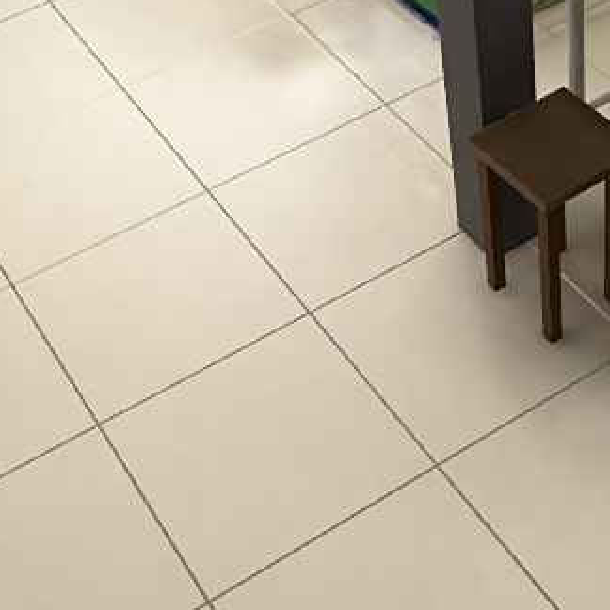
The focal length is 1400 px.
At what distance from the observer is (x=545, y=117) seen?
2.836m

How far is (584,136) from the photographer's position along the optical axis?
2779mm

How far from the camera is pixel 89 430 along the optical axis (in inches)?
119.50

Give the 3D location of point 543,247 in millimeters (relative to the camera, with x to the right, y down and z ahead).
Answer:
(482, -115, 2798)

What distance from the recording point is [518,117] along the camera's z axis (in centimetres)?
284.7

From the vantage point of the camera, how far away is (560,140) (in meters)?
2.782

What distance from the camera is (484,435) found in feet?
9.390

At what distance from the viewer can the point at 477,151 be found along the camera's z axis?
2.812 metres

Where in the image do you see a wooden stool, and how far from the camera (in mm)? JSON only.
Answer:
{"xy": [554, 151], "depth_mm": 2762}

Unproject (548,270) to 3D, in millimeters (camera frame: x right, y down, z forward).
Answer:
(498, -70, 2827)

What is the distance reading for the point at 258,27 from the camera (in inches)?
155.00

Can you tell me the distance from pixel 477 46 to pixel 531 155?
0.803 feet
